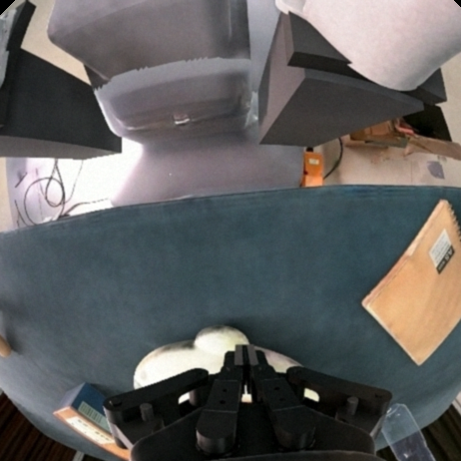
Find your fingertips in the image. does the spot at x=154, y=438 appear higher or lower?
Lower.
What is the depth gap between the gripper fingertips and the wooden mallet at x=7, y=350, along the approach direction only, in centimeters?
8.1 centimeters.
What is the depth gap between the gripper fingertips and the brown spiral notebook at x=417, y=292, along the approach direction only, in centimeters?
3.8 centimeters.
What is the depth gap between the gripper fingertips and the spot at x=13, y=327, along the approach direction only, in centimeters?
7.8 centimeters.
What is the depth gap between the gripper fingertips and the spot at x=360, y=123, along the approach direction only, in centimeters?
8.3 centimeters.
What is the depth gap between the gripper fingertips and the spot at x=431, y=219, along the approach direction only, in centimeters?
1.5 centimeters.
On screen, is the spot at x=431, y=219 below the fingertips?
No.
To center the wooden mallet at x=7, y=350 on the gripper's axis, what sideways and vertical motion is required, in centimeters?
Left 41.8 centimeters / down 10.8 centimeters.
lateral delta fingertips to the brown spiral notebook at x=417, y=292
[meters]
Right 0.197 meters.
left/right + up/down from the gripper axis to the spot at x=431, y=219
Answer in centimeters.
Right 19.9 centimeters / up 11.0 centimeters.
